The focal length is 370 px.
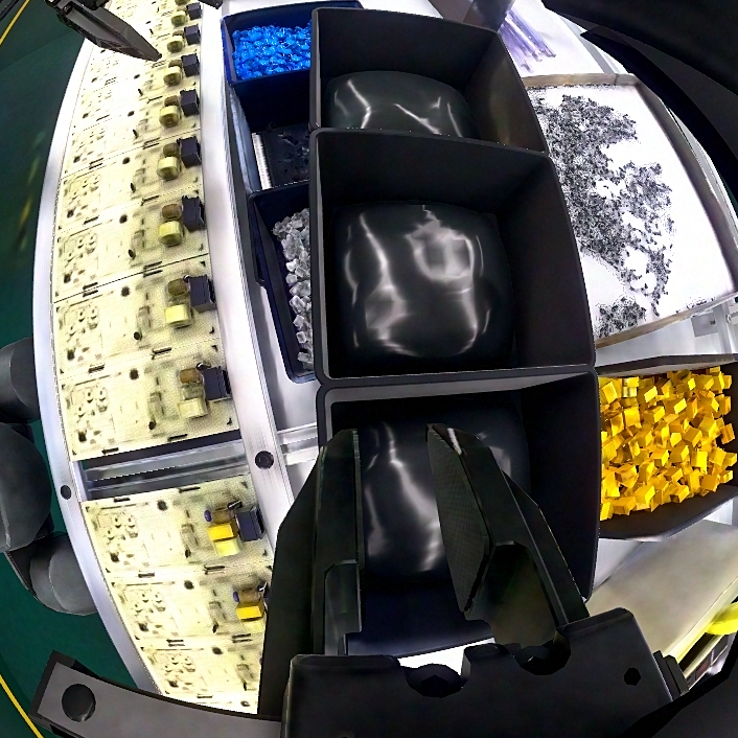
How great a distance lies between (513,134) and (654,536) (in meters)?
0.323

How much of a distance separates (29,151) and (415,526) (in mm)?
1911

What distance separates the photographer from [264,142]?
258 millimetres

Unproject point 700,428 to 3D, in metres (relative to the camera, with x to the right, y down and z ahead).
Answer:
(0.350, 0.062, 0.279)

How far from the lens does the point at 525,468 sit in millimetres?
180

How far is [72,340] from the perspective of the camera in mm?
228

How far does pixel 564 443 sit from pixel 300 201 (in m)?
0.207

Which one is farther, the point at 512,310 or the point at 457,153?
the point at 512,310

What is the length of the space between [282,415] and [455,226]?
20.5cm

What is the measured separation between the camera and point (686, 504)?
0.261 meters

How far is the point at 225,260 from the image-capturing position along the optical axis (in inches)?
9.83

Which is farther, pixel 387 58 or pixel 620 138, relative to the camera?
pixel 620 138

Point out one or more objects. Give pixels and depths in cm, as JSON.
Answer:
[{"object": "shallow white tray", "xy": [706, 231], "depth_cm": 32.3}, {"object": "cream circuit board", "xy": [119, 320], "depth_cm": 23.6}, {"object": "metal rail", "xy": [217, 185], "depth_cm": 25.4}]

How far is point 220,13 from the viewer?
0.275m

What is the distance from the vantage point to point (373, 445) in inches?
6.69

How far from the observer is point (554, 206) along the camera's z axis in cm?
15.9

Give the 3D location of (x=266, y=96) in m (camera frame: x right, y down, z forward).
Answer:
(-0.078, -0.210, 0.226)

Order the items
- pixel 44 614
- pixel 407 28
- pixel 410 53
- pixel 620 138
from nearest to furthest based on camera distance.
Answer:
pixel 407 28 → pixel 410 53 → pixel 620 138 → pixel 44 614
